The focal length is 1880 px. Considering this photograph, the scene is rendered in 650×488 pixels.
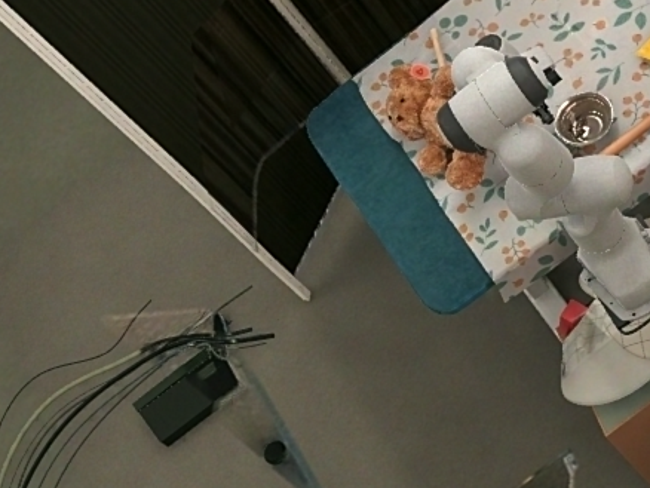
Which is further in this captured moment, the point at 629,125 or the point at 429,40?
the point at 429,40

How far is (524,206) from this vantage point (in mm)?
3710

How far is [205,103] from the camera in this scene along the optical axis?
4.63 m

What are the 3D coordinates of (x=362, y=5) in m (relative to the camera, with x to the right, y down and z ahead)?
(0.098, -0.616, 4.842)

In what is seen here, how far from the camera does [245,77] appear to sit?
472.2 cm

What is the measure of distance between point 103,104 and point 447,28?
83.6 cm

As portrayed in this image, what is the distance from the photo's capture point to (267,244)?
16.416ft

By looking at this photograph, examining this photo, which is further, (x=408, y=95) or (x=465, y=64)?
(x=408, y=95)

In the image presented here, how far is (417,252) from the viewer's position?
13.885 ft

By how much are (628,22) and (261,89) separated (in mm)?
1011

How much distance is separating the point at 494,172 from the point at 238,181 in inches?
33.46

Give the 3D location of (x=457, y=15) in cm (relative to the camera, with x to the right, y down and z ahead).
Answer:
(31.6, -54.3, 446.4)

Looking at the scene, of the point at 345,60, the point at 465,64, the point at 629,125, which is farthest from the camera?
the point at 345,60

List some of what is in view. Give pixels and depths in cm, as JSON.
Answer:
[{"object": "black rectangular box", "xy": [169, 416], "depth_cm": 518.6}, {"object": "metal bowl", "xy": [566, 113], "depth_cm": 417.7}]

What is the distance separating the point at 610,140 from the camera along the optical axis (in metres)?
4.13

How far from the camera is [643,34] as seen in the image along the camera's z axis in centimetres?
421.4

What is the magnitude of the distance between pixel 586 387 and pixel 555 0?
2.941 ft

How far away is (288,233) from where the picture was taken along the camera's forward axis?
16.604 feet
